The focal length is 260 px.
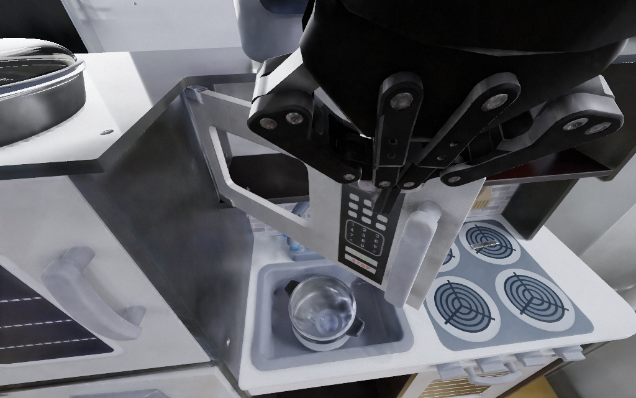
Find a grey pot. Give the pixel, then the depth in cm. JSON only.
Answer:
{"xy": [307, 311], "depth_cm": 51.4}

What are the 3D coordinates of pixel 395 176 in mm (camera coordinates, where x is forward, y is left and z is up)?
(118, -36, 10)

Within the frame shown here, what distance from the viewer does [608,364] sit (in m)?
0.717

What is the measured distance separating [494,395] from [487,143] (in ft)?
2.778

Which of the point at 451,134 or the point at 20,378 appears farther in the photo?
the point at 20,378

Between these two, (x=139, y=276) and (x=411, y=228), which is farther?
(x=139, y=276)

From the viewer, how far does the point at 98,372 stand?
30.3 centimetres

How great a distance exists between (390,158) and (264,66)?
0.189ft

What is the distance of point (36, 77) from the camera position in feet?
0.452

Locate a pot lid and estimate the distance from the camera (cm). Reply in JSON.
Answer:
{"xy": [32, 56], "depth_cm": 14.0}

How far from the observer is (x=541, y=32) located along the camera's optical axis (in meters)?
0.035

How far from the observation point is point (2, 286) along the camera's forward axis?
190 mm

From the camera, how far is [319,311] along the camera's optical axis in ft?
1.687

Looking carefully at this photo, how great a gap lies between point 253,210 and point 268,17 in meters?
0.198

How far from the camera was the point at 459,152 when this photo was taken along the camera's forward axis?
0.304ft

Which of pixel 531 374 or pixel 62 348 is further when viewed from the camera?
pixel 531 374

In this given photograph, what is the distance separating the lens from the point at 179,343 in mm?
276

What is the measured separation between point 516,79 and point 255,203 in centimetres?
26.8

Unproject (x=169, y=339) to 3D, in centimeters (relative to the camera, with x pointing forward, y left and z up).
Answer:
(26.8, 15.4, -14.6)
